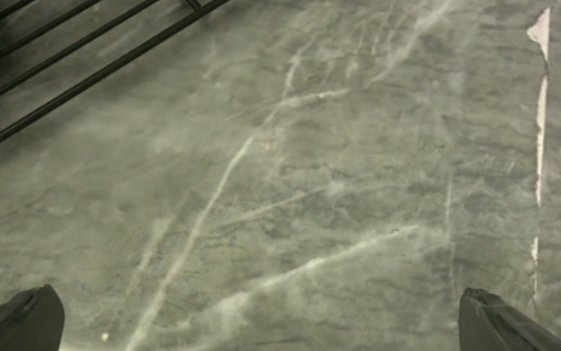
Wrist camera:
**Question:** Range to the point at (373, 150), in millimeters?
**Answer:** 300mm

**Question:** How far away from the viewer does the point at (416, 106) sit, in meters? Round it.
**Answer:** 0.31m

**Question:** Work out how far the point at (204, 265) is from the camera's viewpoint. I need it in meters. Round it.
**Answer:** 0.28m

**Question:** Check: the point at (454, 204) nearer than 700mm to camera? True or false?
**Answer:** True

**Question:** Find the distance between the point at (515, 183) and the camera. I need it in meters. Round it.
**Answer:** 0.29m

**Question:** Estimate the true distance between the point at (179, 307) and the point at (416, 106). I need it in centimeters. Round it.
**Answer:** 13cm

